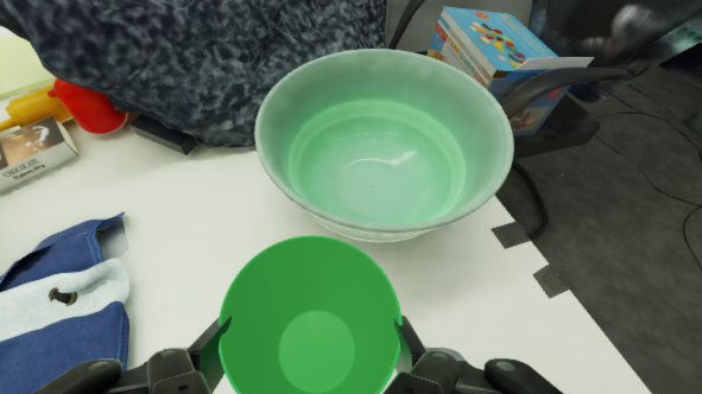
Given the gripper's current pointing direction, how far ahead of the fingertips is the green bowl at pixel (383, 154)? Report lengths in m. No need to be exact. Approx. 0.14 meters.
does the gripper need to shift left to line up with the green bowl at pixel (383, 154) No.
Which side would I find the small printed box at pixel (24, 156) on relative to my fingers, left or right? left
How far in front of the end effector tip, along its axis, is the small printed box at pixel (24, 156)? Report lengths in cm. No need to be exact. Looks like 13 centimeters.
